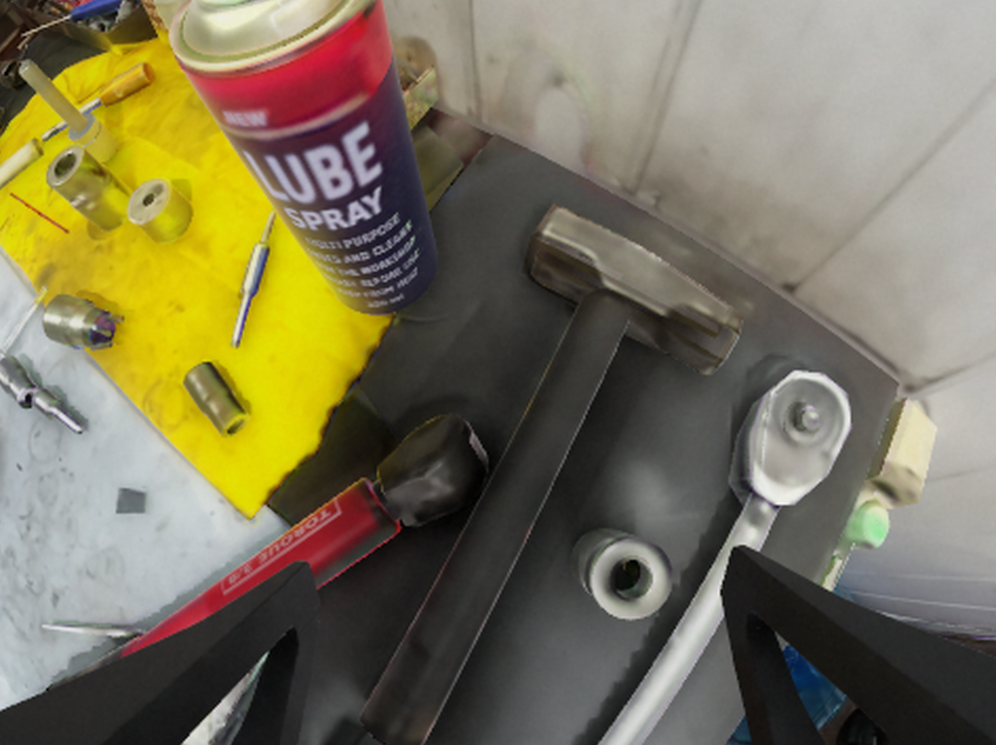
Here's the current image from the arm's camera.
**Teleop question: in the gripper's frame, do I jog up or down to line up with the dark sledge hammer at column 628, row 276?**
In the tool frame, pointing straight at the dark sledge hammer at column 628, row 276 requires the gripper to move up.

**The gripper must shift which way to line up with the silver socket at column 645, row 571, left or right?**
Right!

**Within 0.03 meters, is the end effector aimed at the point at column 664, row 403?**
no

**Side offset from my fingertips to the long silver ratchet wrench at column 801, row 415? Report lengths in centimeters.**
12.8 centimeters right, roughly.

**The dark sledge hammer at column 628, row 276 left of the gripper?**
no

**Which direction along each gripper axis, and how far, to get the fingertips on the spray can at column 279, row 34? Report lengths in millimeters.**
The TCP reaches the spray can at column 279, row 34 after a tool-frame translation of 55 millimeters left, 114 millimeters up and 43 millimeters forward.

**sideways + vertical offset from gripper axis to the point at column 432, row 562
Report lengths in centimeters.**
To center the point at column 432, row 562 on the tool axis, the gripper moves 3.6 centimeters left and 9.3 centimeters down.

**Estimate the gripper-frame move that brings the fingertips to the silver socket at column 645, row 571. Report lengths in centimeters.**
In the gripper's frame, the offset from the fingertips to the silver socket at column 645, row 571 is 5.1 centimeters right, 6.4 centimeters down and 7.1 centimeters forward.

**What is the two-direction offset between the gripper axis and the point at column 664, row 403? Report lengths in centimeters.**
The sideways and vertical offset from the gripper's axis to the point at column 664, row 403 is 7.5 centimeters right and 3.3 centimeters down.

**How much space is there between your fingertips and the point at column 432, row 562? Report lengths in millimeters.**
Roughly 148 millimeters.

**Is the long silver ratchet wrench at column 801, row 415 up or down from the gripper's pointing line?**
In the gripper's own frame, the vertical direction toward the long silver ratchet wrench at column 801, row 415 is down.

